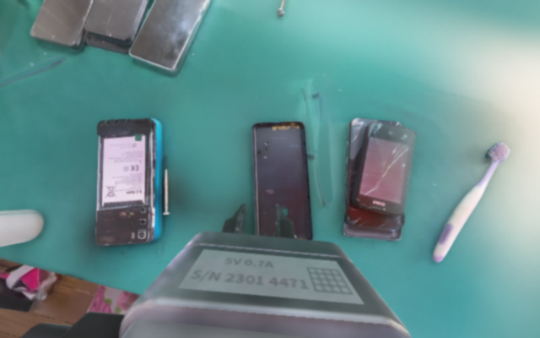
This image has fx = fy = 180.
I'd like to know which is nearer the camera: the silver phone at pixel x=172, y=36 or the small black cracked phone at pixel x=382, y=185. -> small black cracked phone
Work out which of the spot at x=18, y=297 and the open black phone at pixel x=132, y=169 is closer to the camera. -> open black phone at pixel x=132, y=169
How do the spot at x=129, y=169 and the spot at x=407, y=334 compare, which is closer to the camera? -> spot at x=407, y=334
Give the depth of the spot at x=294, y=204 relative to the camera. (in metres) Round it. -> 0.25
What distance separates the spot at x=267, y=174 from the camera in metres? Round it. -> 0.26
